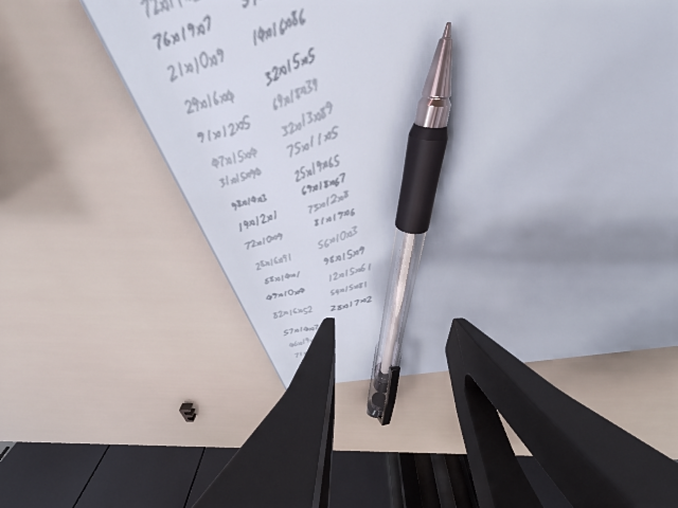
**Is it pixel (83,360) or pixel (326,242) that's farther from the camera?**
pixel (83,360)

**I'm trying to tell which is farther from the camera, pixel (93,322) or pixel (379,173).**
pixel (93,322)

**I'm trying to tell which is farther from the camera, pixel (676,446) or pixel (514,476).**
pixel (676,446)

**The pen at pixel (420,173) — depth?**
about 8.8 cm

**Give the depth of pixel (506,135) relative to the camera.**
about 9.1 cm

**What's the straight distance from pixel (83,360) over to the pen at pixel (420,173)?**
about 17.7 cm

